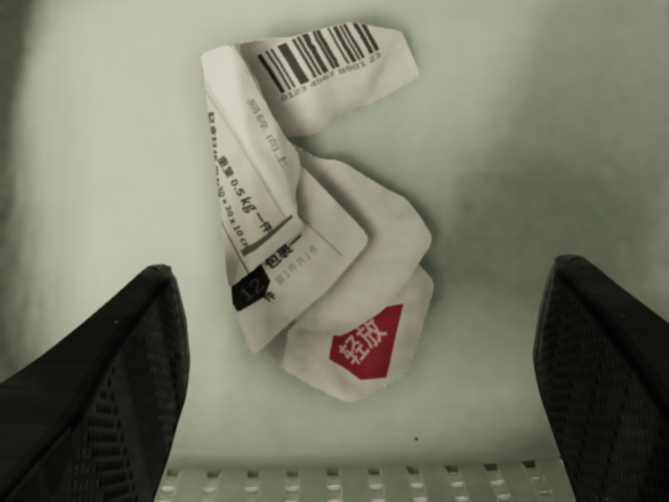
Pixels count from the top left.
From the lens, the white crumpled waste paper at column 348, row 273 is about 16 centimeters away.
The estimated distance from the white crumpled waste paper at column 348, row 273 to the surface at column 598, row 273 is 7 centimeters.
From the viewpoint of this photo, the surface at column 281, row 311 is 16 centimeters away.
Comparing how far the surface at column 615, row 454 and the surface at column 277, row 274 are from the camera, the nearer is the surface at column 615, row 454.
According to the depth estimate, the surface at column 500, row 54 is 17 centimeters from the camera.
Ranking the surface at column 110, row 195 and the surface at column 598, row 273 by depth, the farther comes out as the surface at column 110, row 195.
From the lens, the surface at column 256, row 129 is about 14 centimeters away.
